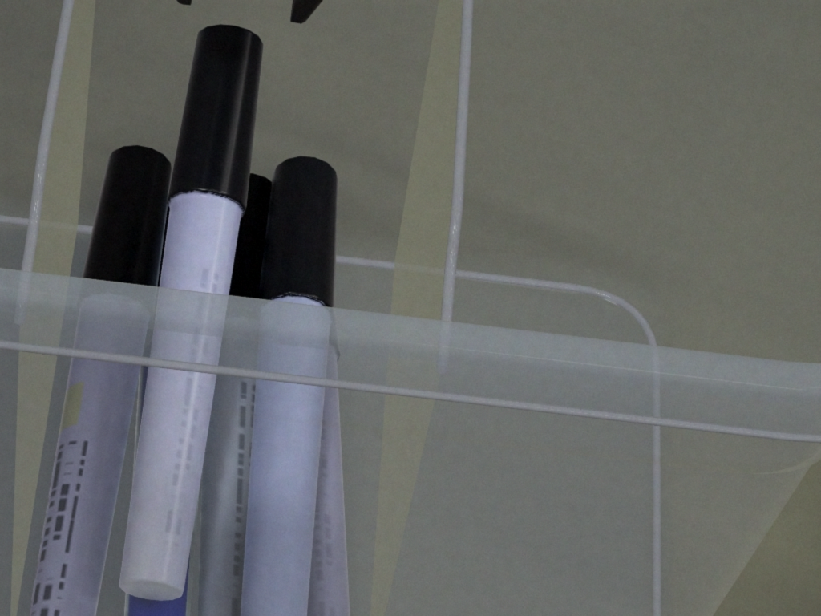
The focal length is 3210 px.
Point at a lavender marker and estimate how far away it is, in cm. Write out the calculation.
Pixel: (206, 258)
Opposite edges: (165, 238), (235, 246)
Apparent size = sqrt((235 - 165)^2 + (246 - 238)^2) = 70 px
True size ≈ 1.6 cm
Distance = focal length * true size / apparent size = 3210 * 1.6 / 70 = 73.4 cm
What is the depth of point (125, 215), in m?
0.77
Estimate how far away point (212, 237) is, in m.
0.73
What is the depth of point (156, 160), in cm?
77.8
